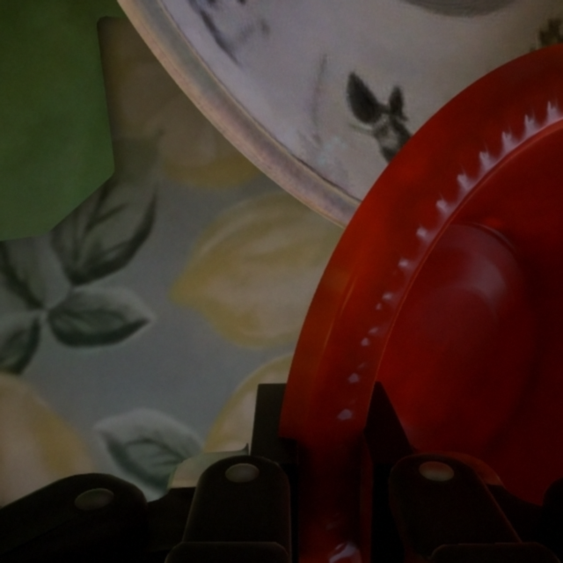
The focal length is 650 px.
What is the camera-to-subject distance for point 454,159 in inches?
4.13

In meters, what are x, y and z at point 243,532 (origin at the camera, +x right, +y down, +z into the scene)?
(-0.004, 0.027, 0.071)

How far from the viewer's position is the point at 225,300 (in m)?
0.24

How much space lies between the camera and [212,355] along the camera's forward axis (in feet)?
0.81

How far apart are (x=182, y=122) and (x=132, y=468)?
0.413 ft

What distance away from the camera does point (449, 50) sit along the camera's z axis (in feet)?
0.84

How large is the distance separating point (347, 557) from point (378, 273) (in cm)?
4.8

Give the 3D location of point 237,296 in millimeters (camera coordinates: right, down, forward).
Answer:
(-16, 5, 246)

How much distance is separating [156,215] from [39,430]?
83 millimetres

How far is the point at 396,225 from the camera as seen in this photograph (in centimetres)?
10.2

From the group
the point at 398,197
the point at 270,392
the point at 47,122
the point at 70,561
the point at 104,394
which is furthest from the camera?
the point at 104,394

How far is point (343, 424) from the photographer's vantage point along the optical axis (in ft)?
0.34

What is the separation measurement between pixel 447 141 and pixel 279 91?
109 mm

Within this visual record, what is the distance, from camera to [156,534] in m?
0.08

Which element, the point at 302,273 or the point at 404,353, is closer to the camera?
the point at 404,353

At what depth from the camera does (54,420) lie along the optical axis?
0.22 metres

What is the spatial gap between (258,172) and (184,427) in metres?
0.10

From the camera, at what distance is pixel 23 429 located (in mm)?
218

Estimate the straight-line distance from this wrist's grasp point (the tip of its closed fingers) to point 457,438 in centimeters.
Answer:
7.3

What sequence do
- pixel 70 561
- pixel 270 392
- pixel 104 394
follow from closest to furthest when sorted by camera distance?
pixel 70 561
pixel 270 392
pixel 104 394

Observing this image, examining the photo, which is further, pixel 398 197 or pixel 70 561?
pixel 398 197

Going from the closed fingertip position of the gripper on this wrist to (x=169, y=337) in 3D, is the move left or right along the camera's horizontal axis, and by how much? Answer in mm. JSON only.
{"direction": "left", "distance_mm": 49}

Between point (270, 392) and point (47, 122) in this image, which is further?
point (47, 122)

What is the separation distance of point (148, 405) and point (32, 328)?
1.97 inches

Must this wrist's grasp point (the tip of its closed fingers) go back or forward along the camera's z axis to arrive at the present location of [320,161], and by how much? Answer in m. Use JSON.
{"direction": "forward", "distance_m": 0.059}

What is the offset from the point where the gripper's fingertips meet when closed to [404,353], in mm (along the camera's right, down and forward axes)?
(24, -11, 40)

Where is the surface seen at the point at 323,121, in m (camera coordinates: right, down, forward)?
(0.014, -0.053, 0.214)
